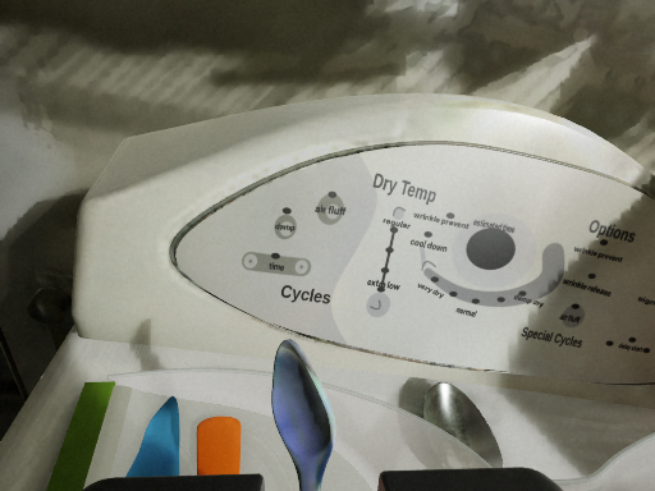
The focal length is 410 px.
<question>Now determine: the small light blue spoon at (301, 427) or the blue knife at (164, 439), which is farther from the camera? Format: JSON</question>
<answer>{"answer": "blue knife"}</answer>
<question>Now determine: the surface at (302, 255) or the surface at (141, 47), which is farther from the camera? Format: JSON</question>
<answer>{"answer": "surface at (141, 47)"}</answer>
<question>Now determine: the surface at (30, 253) or the surface at (175, 214), which is farther from the camera? Format: JSON</question>
<answer>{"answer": "surface at (30, 253)"}</answer>
<question>Now determine: the surface at (621, 96) or the surface at (397, 251), which is farther from the camera? Format: JSON</question>
<answer>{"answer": "surface at (621, 96)"}</answer>
<question>At what distance from the camera does the surface at (461, 352) appear (mm)? Format: JSON</question>
<answer>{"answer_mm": 255}</answer>
<question>Roughly how far is the small light blue spoon at (301, 427) from the blue knife at (164, 439) in the actual scene (mm)? Format: JSON</question>
<answer>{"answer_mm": 109}</answer>
<question>So how far is the surface at (141, 47) from the surface at (302, 255) (mm)? Format: JSON</question>
<answer>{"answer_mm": 371}</answer>
